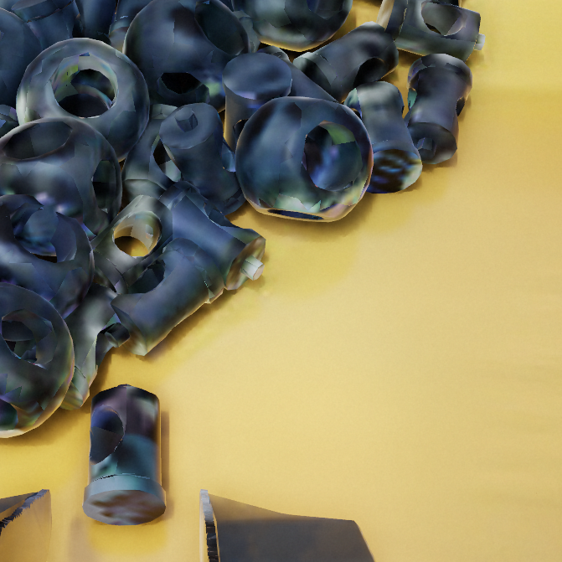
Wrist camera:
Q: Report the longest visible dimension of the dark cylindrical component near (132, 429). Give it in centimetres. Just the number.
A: 1.6
